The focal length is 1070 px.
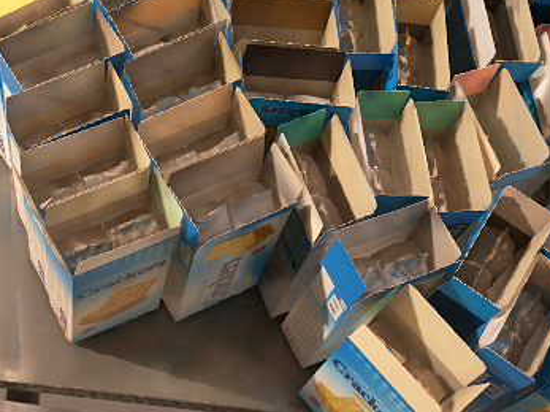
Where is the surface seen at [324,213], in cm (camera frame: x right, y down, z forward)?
(5.0, 0.7, 109.1)

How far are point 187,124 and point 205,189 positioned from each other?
7.1 centimetres

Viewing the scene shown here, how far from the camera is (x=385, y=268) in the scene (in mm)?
1084

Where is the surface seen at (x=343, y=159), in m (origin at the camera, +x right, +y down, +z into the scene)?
(0.069, -0.047, 1.084)

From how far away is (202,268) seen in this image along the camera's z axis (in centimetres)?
111.4

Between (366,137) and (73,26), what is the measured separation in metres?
0.330

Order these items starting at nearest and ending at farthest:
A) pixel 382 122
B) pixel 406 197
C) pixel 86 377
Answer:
pixel 406 197 → pixel 382 122 → pixel 86 377

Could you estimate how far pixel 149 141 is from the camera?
3.543ft

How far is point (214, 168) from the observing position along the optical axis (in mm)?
1053

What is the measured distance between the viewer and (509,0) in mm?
1215

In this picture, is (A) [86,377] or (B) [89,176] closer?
(B) [89,176]

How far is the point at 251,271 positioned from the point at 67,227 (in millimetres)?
258

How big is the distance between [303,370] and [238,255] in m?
0.209

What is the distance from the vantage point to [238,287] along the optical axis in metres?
1.273

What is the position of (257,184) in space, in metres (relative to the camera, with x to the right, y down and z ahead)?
(-0.018, -0.022, 1.110)

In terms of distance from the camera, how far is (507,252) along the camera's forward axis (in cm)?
112.7

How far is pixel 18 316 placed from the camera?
4.072 feet

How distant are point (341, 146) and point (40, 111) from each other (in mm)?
308

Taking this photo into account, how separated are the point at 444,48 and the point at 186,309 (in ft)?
1.372

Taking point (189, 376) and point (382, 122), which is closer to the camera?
point (382, 122)

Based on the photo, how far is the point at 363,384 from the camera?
108.0 centimetres

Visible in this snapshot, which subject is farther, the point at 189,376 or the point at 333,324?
the point at 189,376

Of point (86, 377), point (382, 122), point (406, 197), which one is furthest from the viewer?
point (86, 377)
